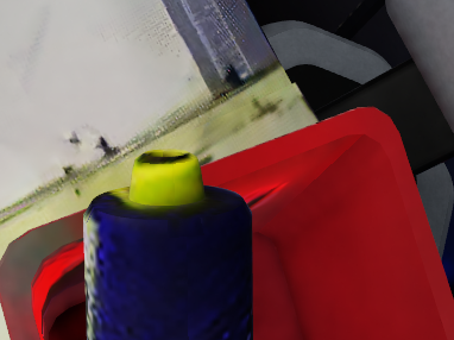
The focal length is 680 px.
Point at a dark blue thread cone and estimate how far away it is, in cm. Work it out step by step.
Position in the image: (181, 230)
Edges: (85, 290), (253, 287)
Size in the image = sqrt((253 - 85)^2 + (290 - 287)^2) = 168 px
Real size ≈ 4.7 cm
Distance from the camera = focal length * real size / size in the image = 680 * 4.7 / 168 = 19.0 cm
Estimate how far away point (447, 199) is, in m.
1.04
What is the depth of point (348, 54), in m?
1.05
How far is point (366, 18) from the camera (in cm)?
116.1
